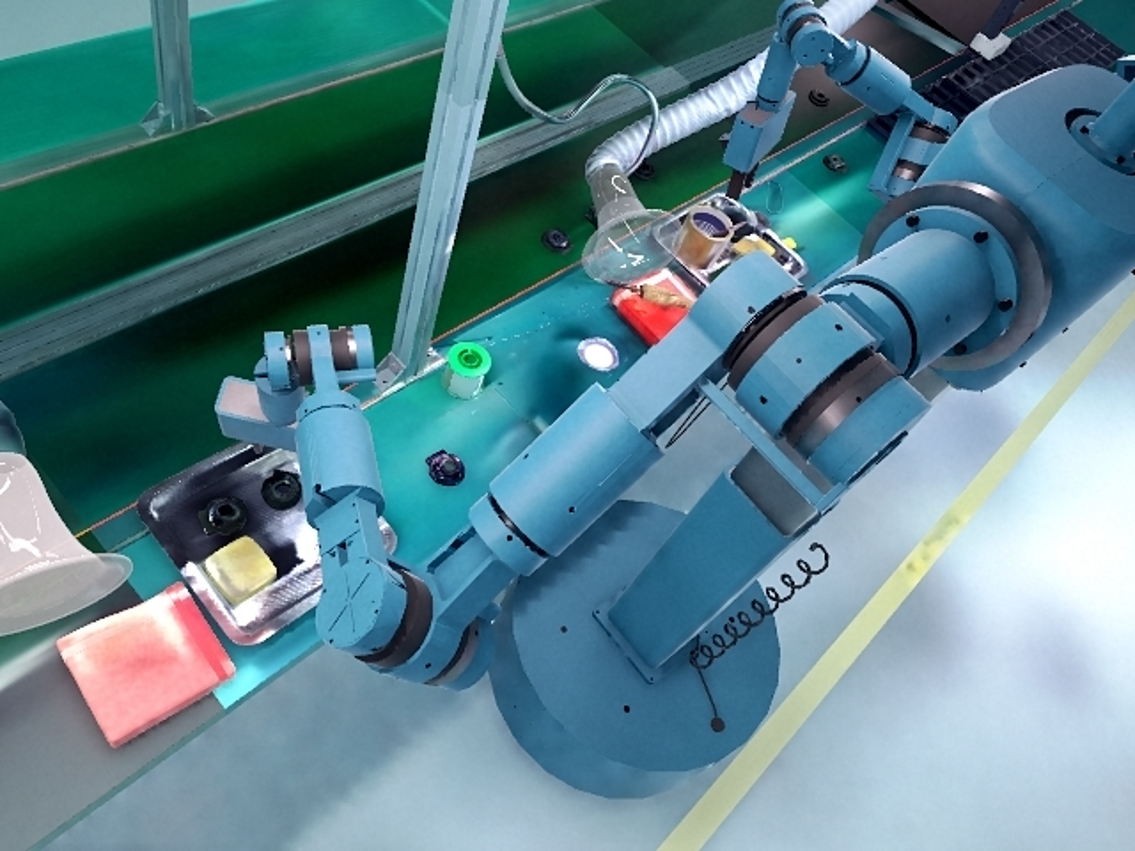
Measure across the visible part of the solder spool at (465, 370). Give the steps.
Real size ~ 8.7 cm
Opposite edges: (456, 398), (474, 344)
Size in pixels = sqrt((474 - 456)**2 + (398 - 344)**2) = 57 px
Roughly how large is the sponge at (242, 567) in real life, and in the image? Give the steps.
Real size ~ 6.8 cm
Opposite edges: (216, 586), (265, 553)
Size in pixels = sqrt((265 - 216)**2 + (586 - 553)**2) = 59 px
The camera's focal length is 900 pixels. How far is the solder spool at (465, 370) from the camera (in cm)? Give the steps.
Depth = focal length * real size / size in pixels = 900 * 8.7 / 57 = 137.4 cm
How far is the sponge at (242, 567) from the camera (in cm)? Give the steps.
Depth = focal length * real size / size in pixels = 900 * 6.8 / 59 = 103.7 cm
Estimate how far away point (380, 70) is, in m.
1.732
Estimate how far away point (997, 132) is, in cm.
77.9
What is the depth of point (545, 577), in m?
1.772
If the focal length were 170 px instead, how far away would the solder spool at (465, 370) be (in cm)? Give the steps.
Depth = focal length * real size / size in pixels = 170 * 8.7 / 57 = 25.9 cm
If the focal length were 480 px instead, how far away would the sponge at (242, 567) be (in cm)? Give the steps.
Depth = focal length * real size / size in pixels = 480 * 6.8 / 59 = 55.3 cm
